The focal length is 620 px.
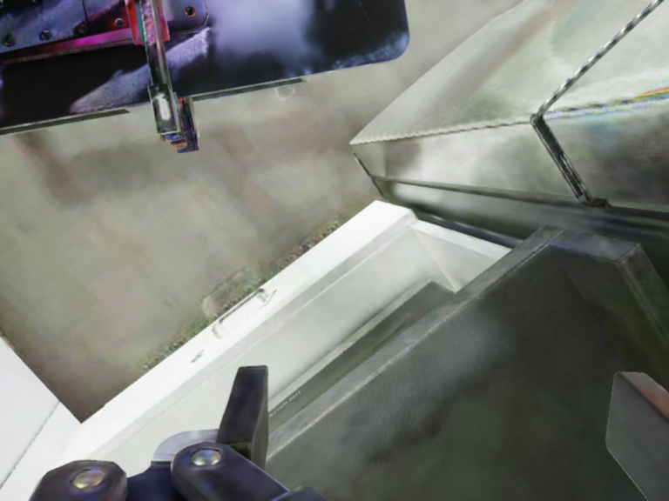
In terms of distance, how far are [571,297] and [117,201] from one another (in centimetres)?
101.1

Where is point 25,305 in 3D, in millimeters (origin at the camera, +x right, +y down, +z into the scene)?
(-644, 115, 1299)

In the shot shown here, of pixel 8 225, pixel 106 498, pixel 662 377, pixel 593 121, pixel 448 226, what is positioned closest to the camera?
pixel 106 498

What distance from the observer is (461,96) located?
79.9cm

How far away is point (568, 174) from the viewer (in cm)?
53.0

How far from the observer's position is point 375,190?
1.391 meters

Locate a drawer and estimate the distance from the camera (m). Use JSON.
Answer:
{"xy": [300, 278], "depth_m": 1.098}

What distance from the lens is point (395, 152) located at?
0.990 metres

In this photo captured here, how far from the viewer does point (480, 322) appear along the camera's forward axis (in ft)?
1.769

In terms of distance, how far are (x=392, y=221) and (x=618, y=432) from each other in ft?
2.923

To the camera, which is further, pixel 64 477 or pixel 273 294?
pixel 273 294

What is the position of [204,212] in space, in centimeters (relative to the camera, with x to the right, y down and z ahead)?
(-27.9, -8.1, 133.4)

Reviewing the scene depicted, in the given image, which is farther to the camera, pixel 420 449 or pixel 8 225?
pixel 8 225

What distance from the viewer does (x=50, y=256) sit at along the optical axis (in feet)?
4.243

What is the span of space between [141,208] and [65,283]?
22.4cm

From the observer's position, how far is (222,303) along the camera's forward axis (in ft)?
4.489

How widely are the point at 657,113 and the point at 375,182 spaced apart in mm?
938

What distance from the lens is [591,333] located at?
1.834ft
